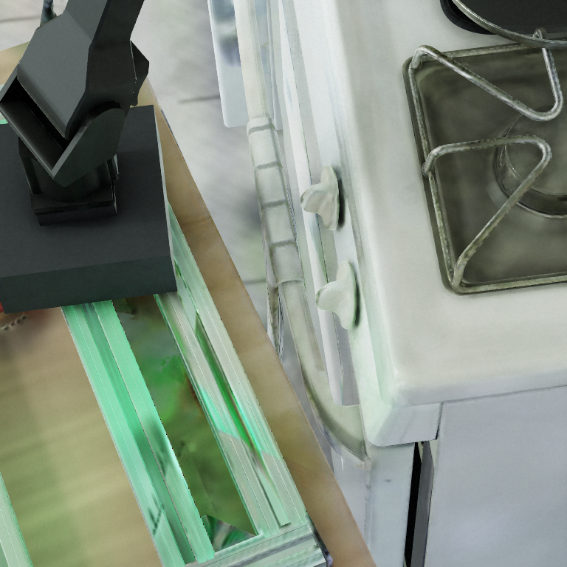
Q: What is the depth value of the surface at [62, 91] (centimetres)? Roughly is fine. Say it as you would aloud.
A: One hundred twenty-one centimetres
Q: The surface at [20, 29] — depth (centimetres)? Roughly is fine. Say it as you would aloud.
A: Two hundred fifty-two centimetres
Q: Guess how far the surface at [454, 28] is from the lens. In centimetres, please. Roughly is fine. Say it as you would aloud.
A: One hundred forty centimetres
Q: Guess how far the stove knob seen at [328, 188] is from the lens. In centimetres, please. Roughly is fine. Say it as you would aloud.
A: One hundred thirty-eight centimetres
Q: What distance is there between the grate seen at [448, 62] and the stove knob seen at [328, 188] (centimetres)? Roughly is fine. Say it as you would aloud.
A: Fourteen centimetres
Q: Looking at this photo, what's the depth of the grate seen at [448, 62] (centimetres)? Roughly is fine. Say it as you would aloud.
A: One hundred thirty-four centimetres
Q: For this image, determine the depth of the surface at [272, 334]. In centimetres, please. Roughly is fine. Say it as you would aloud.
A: One hundred fifty-three centimetres
